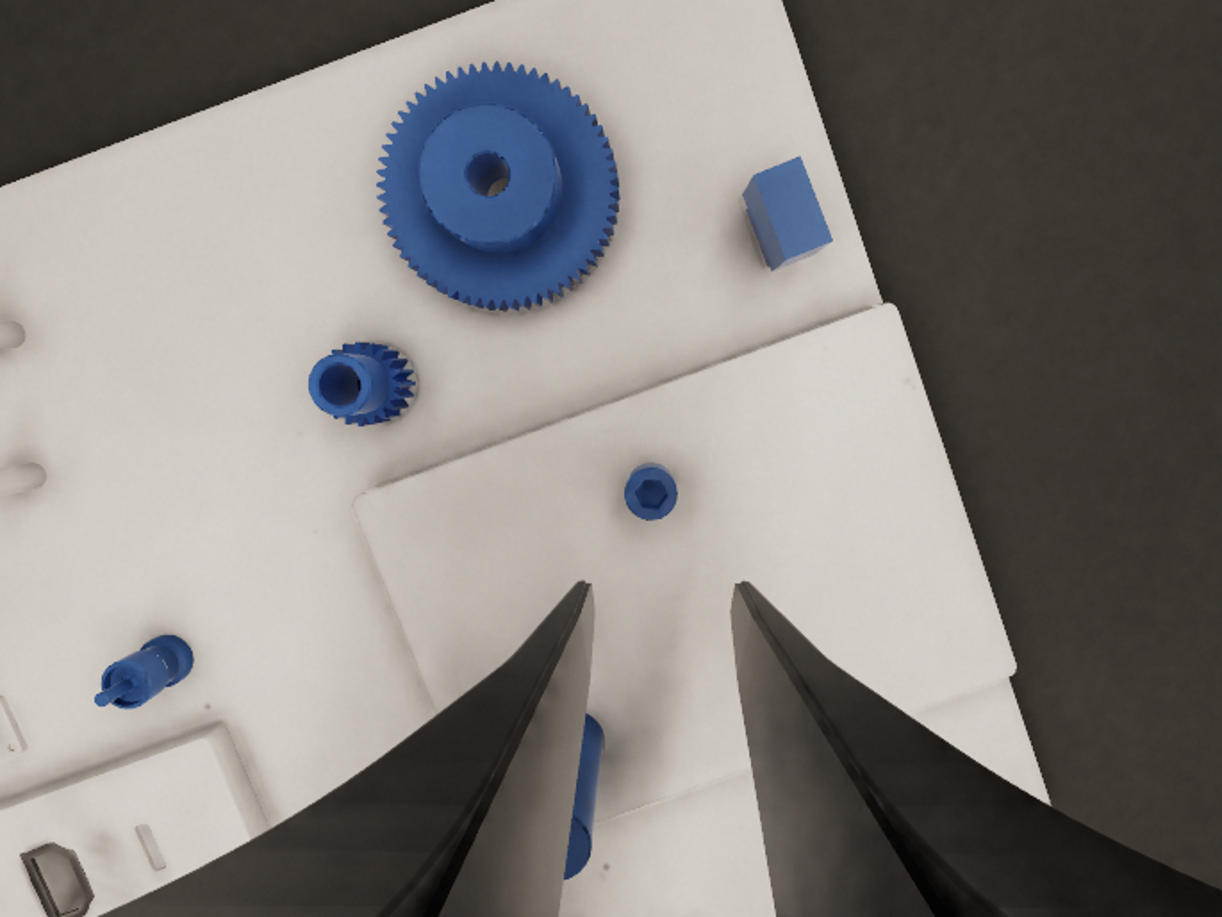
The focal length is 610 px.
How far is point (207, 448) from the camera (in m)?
0.17
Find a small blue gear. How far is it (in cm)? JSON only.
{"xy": [336, 386], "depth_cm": 15.8}
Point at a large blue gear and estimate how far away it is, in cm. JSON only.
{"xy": [441, 157], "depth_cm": 14.7}
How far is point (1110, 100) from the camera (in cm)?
17.2
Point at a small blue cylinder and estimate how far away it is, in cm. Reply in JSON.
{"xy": [648, 486], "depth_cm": 14.8}
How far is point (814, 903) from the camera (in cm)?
6.8
